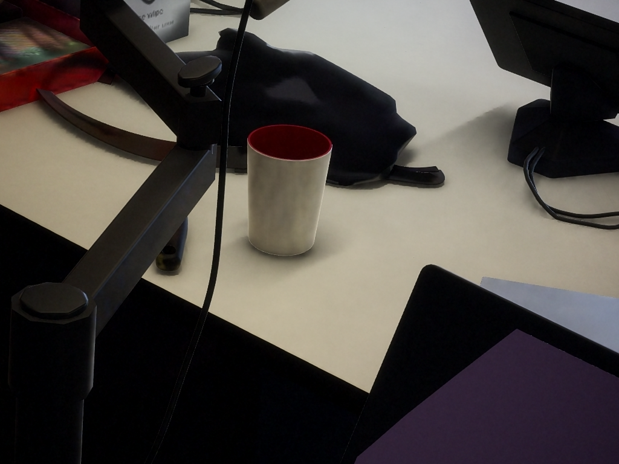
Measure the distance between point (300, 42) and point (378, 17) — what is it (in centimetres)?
14.7

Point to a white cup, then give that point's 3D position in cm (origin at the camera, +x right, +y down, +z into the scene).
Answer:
(281, 189), at (-2.7, -4.2, 209.4)

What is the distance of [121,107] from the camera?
242.6cm

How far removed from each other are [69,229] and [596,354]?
121.7cm

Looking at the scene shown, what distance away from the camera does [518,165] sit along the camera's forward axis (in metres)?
2.375

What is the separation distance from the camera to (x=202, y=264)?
2.108m

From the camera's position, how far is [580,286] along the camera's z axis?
84.02 inches

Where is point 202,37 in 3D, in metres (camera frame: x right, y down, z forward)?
(-0.132, -0.239, 2.636)

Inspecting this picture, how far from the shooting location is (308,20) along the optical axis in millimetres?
2715

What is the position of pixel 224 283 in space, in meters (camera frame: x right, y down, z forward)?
(-0.082, 0.050, 2.077)

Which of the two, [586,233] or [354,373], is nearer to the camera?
[354,373]

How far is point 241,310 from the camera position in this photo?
2033 millimetres

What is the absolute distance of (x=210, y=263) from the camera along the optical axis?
2.111m

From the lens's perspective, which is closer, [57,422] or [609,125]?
[57,422]

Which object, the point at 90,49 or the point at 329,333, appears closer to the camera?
the point at 329,333

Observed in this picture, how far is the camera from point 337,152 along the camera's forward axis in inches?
90.83

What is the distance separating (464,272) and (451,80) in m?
0.496

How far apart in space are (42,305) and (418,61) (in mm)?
1688
